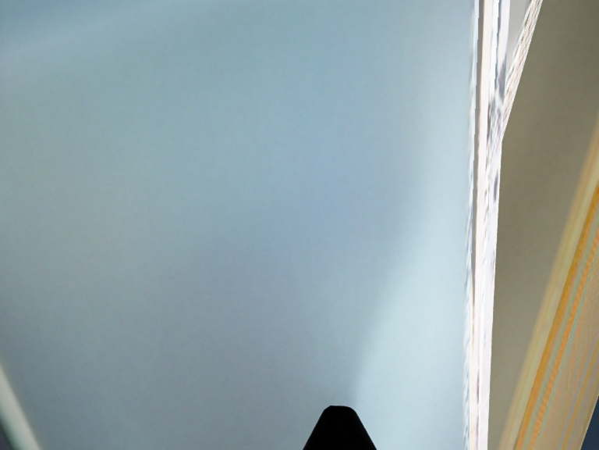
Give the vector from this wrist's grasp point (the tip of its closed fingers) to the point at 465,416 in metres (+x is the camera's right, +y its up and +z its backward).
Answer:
(0.028, -0.006, -0.034)

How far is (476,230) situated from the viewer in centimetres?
13.1

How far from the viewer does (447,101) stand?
0.345 feet

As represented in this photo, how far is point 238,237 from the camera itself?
85 millimetres

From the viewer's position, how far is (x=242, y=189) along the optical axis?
83 millimetres

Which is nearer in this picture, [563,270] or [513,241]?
[513,241]

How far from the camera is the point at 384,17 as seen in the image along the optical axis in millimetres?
89

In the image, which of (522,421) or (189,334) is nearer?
(189,334)

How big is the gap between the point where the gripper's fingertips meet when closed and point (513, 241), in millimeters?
95

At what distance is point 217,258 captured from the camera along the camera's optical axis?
0.084 m

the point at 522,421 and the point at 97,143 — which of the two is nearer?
the point at 97,143

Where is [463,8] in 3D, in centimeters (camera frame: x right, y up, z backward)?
(2.3, 3.0, -10.0)

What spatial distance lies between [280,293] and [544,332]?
155mm

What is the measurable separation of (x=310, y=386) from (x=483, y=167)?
49mm

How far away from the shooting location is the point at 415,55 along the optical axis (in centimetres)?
9.6

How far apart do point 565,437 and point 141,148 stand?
234 mm

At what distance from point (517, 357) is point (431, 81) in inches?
5.46

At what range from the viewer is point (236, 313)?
0.295 ft

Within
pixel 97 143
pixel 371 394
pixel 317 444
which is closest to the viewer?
pixel 97 143

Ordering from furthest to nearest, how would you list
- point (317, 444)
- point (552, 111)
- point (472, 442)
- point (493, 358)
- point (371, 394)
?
point (493, 358) → point (552, 111) → point (472, 442) → point (371, 394) → point (317, 444)

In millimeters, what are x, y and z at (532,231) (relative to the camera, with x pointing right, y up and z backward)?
(64, -2, -197)

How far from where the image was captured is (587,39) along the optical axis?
0.603ft

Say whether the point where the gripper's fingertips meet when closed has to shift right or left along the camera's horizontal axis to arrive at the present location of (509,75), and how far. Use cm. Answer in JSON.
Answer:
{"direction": "right", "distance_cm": 3.6}

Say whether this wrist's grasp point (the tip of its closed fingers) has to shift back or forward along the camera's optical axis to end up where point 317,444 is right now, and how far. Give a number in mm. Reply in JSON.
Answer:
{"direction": "back", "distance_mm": 20}

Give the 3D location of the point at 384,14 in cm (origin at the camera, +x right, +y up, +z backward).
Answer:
(1.1, 2.6, -8.9)

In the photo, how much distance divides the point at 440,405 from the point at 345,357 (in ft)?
0.124

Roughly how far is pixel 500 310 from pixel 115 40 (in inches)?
6.17
